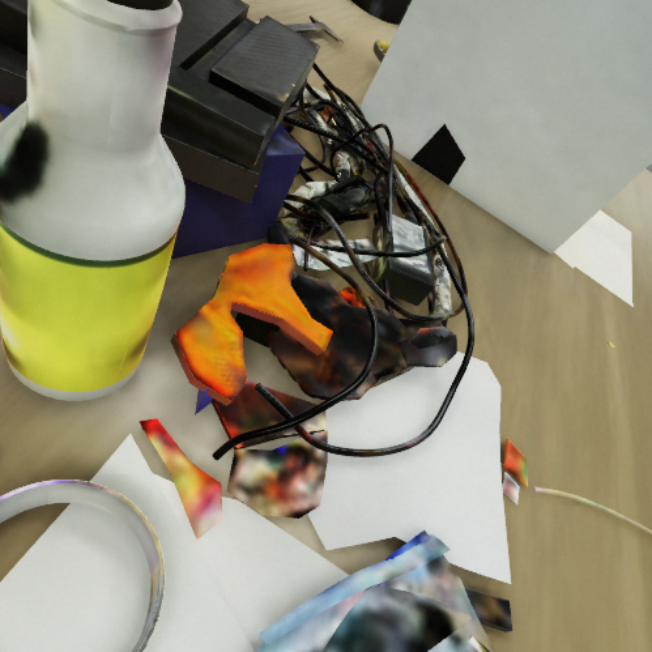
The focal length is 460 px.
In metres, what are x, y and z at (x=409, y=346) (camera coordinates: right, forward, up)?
(0.060, 0.338, -0.016)

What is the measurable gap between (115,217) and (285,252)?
0.533ft

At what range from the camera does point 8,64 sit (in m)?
0.221

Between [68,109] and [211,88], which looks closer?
[68,109]

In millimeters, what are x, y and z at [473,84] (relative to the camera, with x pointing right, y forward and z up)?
(155, 508, 254)

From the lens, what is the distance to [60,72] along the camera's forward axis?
125 millimetres

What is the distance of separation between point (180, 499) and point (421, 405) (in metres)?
0.181

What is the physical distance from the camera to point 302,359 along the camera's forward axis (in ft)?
0.960

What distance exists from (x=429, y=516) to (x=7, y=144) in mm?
272

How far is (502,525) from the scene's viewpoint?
0.961ft

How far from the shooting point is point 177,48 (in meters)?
0.255

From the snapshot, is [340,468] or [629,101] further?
[629,101]

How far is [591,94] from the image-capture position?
47.8 cm

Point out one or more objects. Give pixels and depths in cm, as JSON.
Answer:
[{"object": "spray bottle", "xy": [68, 333], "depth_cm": 18.9}]

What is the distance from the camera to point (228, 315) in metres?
0.266

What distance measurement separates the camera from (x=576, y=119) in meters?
0.494

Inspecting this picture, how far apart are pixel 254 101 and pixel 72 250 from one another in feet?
0.512

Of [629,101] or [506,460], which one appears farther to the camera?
[629,101]
